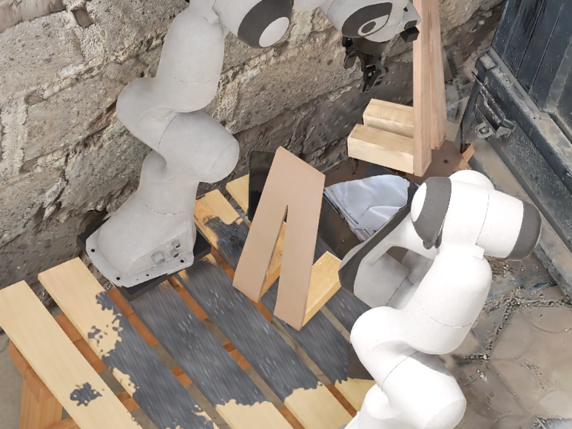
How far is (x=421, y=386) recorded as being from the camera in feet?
11.903

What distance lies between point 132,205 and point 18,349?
0.351m

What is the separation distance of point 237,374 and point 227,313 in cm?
13.8

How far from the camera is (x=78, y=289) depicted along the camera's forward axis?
4.140 metres

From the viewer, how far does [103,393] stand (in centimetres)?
402.4

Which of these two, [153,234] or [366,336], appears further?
[153,234]

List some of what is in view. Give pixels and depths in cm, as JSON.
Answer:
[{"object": "wooden slatted bench", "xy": [92, 316], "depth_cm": 411.5}, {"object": "crumpled whitish sheet", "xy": [362, 207], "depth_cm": 458.0}]

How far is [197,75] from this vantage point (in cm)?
373.6

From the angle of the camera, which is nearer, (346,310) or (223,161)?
(223,161)

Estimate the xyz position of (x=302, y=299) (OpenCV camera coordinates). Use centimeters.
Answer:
(3.1, 16.2, 408.5)

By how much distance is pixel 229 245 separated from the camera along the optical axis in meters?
4.256

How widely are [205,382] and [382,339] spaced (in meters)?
0.542

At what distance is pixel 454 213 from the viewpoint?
11.414 ft

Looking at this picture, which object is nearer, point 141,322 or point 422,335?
point 422,335

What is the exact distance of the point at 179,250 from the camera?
4152 mm

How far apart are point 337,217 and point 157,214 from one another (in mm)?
646

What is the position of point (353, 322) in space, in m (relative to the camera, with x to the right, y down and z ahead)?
(0.132, 0.213, 4.198)

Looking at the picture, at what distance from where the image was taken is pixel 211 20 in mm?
3702
